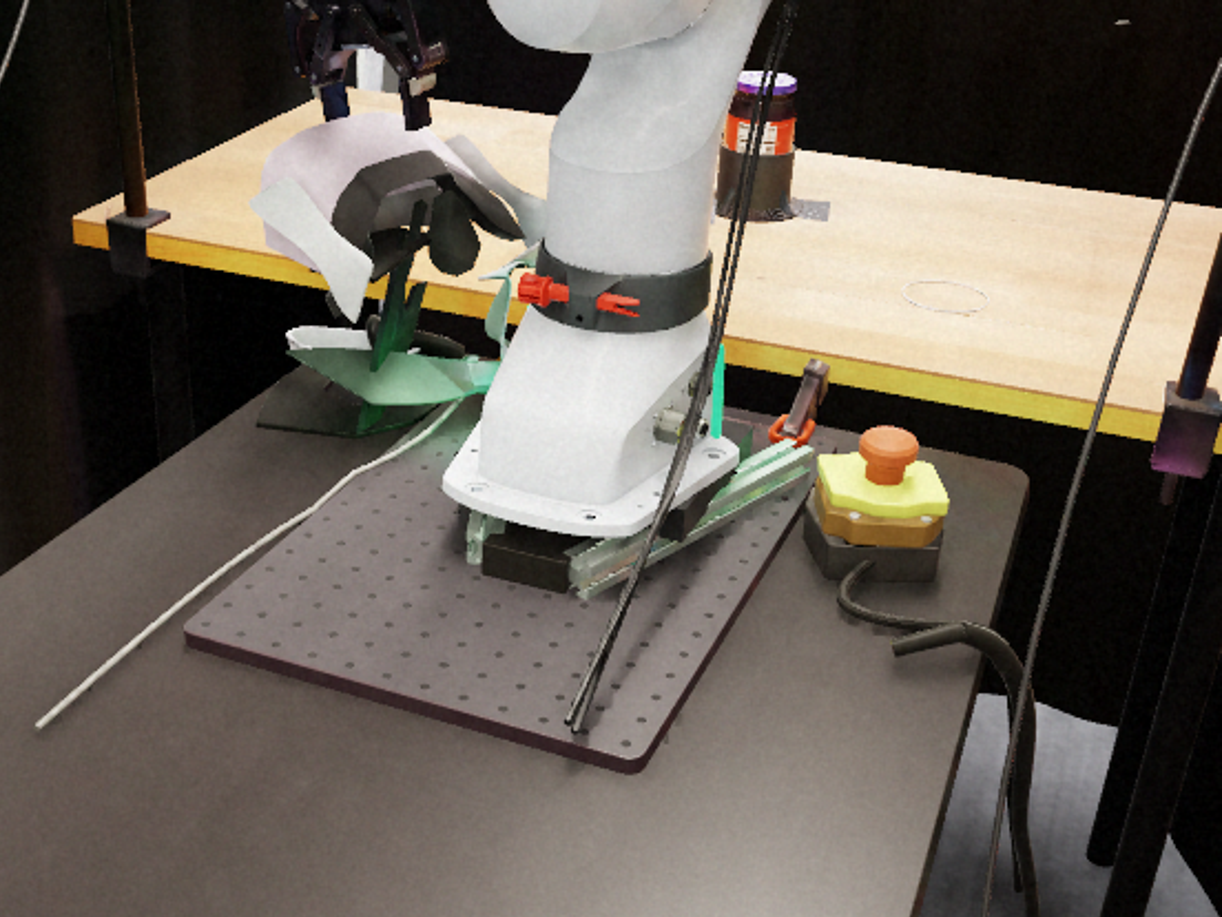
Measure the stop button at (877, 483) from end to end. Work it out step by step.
Actual size: about 10.5 cm
Edge pixels: (872, 582), (880, 427)
Size in the image = sqrt((880 - 872)^2 + (582 - 427)^2) = 155 px
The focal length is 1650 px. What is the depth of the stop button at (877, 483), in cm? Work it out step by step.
Distance from the camera = focal length * actual size / size in the image = 1650 * 10.5 / 155 = 111.8 cm
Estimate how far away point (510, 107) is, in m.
2.383
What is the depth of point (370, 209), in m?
1.202
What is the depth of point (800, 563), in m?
1.145
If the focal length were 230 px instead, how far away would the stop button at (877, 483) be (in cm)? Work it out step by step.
Distance from the camera = focal length * actual size / size in the image = 230 * 10.5 / 155 = 15.6 cm
